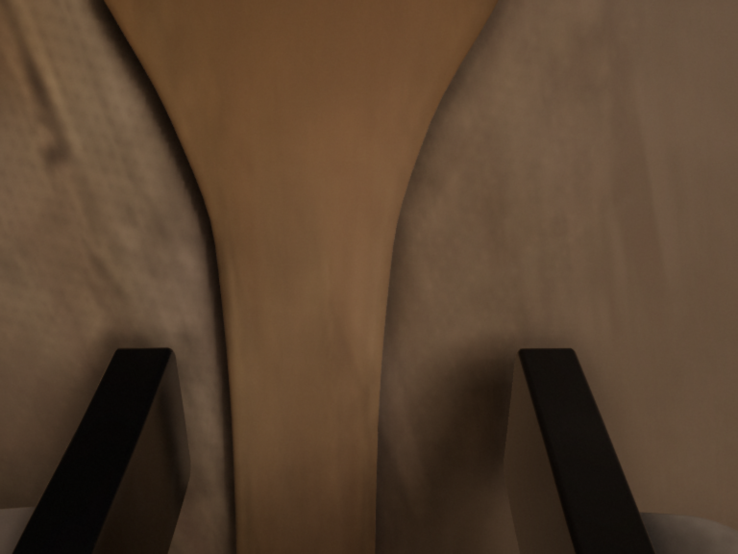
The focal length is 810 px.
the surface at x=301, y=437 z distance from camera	114 mm
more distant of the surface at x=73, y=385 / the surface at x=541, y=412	the surface at x=73, y=385
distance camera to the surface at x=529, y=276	109 mm
